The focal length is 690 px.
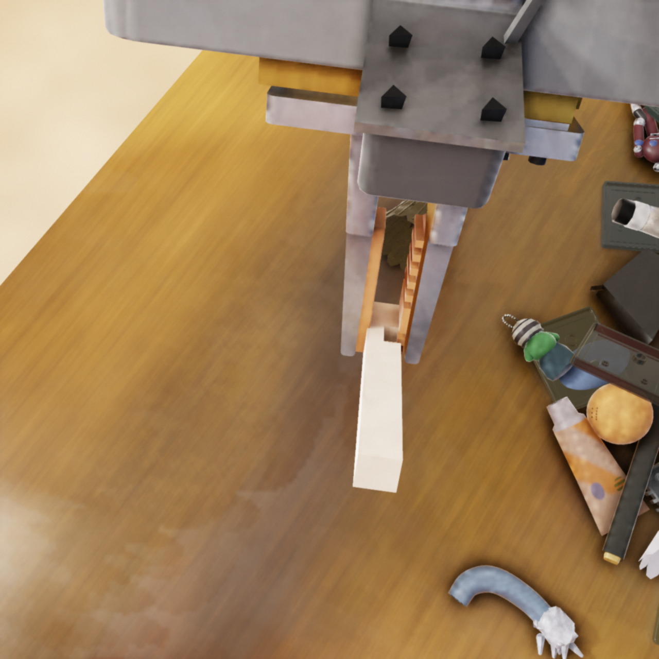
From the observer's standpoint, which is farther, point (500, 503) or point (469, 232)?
point (469, 232)

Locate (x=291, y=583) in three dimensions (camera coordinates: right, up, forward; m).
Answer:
(-0.024, -0.159, 0.435)

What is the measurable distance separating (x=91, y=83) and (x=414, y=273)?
158.4 centimetres

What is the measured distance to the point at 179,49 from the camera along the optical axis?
1.570 meters

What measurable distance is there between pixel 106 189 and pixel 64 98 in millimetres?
1153

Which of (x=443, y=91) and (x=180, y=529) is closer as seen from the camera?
(x=443, y=91)

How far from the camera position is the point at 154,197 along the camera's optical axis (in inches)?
21.58

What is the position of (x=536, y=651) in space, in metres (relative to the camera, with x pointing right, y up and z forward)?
(0.122, -0.189, 0.408)

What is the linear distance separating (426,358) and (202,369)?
15.8 cm

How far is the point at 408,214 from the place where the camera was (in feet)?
1.509

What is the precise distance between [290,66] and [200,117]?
0.456 m

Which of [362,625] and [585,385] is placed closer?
[362,625]

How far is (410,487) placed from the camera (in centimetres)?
44.9

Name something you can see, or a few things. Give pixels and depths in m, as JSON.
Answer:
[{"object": "white rectangular block", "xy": [377, 392], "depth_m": 0.162}, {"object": "orange squeeze tube", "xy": [602, 492], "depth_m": 0.426}, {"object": "doll keychain", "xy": [551, 361], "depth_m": 0.444}, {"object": "translucent plastic panel", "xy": [635, 356], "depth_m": 0.442}]

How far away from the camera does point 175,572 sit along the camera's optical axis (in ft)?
1.458

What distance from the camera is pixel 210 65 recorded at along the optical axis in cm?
59.1

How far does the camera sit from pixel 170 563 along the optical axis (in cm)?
44.7

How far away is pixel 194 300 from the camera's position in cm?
51.2
